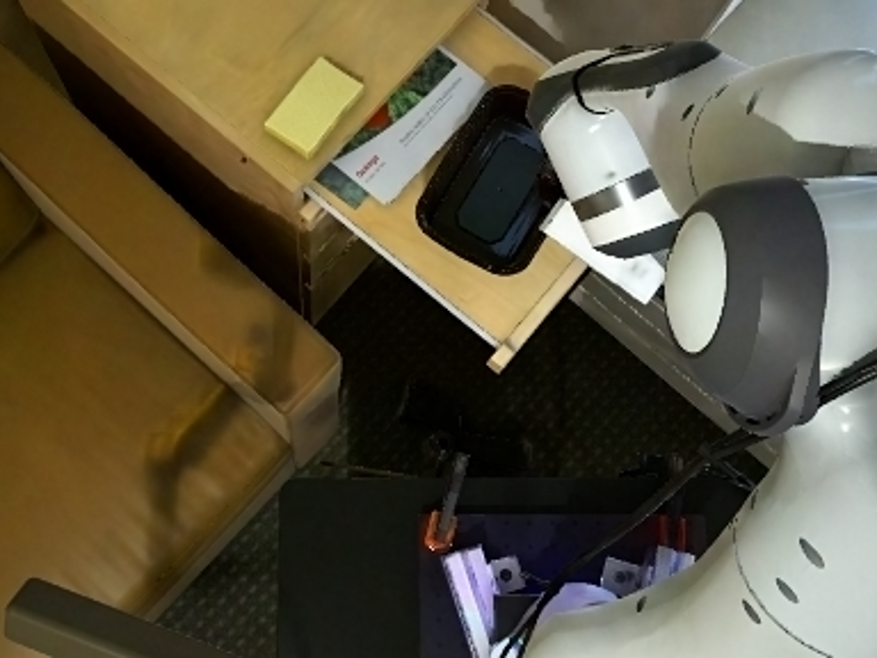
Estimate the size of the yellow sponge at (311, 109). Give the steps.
Real size ≈ 11.4 cm
Edges: (285, 142), (342, 72)
Size in the image = √((342 - 285)² + (142 - 72)²) = 90 px
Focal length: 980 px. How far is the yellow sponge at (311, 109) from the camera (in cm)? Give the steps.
Depth = focal length × real size / size in the image = 980 × 11.4 / 90 = 124.1 cm
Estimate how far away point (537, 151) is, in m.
1.187
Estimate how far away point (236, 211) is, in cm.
146.6
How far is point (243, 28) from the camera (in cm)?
122.8
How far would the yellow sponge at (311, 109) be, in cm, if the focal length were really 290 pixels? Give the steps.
Depth = focal length × real size / size in the image = 290 × 11.4 / 90 = 36.7 cm
